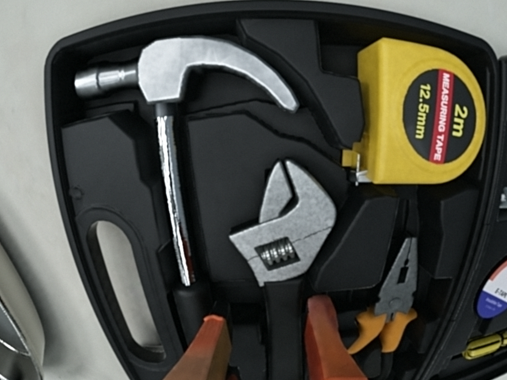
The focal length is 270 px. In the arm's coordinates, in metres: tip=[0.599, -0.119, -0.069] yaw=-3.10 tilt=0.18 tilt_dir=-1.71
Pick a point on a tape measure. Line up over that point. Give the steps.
Tape measure: at (437, 137)
Spot straight below the gripper: (268, 307)
Gap right in the image ~ 0.065 m
Gap up in the image ~ 0.086 m
Image right, in the arm's axes = (cos(yaw), sin(yaw)) = (cos(-3.10), sin(-3.10)) = (-0.999, -0.042)
Image up, in the arm's axes = (-sin(yaw), cos(yaw)) = (0.042, -0.999)
Move = gap right * image right + gap up * image up = 0.065 * (-0.999, -0.042) + 0.086 * (0.042, -0.999) = (-0.061, -0.089) m
Goal = tip + move = (0.599, -0.119) + (-0.061, -0.089) = (0.538, -0.208) m
Distance to move = sqrt((-0.061)**2 + (-0.089)**2) = 0.108 m
Lined up already (within 0.02 m)? 0.108 >= 0.02, so no
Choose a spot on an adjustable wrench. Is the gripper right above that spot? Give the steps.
Adjustable wrench: at (293, 235)
Spot straight below the gripper: (268, 307)
Gap right in the image ~ 0.011 m
Gap up in the image ~ 0.042 m
Image right, in the arm's axes = (cos(yaw), sin(yaw)) = (cos(-3.10), sin(-3.10)) = (-0.999, -0.042)
Image up, in the arm's axes = (-sin(yaw), cos(yaw)) = (0.042, -0.999)
Move = gap right * image right + gap up * image up = 0.011 * (-0.999, -0.042) + 0.042 * (0.042, -0.999) = (-0.009, -0.042) m
Goal = tip + move = (0.599, -0.119) + (-0.009, -0.042) = (0.590, -0.161) m
Distance to move = sqrt((-0.009)**2 + (-0.042)**2) = 0.043 m
Lined up (within 0.02 m)? 0.043 >= 0.02, so no
